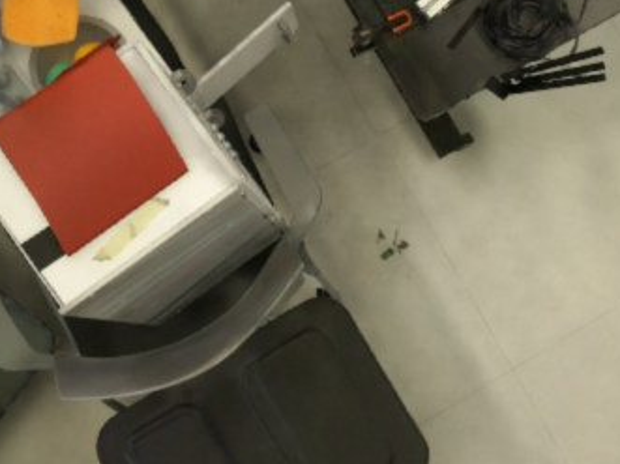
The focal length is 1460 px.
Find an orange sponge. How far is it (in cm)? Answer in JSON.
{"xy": [23, 14], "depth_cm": 232.8}
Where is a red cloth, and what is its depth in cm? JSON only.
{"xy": [73, 124], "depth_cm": 199.8}
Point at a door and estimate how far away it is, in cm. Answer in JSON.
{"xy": [266, 34], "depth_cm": 257.3}
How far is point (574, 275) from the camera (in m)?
3.285
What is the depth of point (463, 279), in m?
3.263
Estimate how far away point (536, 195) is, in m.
3.309
